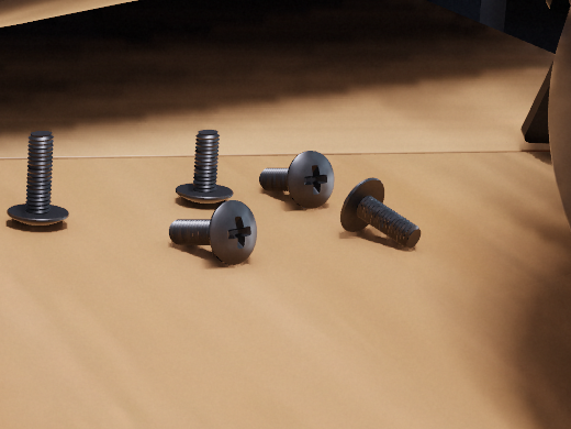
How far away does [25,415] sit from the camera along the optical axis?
36.9 cm

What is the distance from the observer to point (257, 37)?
77.1 cm

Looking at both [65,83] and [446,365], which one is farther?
[65,83]

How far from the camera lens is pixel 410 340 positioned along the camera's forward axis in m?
0.427

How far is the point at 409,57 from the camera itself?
0.752 m

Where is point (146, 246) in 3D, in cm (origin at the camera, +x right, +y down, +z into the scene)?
(-3.3, 0.8, 48.2)

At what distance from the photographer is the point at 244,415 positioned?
1.237ft

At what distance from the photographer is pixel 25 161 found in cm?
55.6

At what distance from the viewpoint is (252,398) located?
1.266ft

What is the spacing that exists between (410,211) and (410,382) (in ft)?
0.442

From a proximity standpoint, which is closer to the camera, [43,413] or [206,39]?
[43,413]

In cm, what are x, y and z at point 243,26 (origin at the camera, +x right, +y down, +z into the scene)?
(-1.6, -7.3, 79.3)

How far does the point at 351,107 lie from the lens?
0.657 metres

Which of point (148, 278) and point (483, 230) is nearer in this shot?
point (148, 278)

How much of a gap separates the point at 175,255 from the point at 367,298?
5.0cm

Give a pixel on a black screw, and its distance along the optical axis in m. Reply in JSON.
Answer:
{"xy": [236, 243], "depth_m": 0.470}

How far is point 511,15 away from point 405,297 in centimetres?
60.8

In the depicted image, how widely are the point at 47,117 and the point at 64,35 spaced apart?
0.461ft
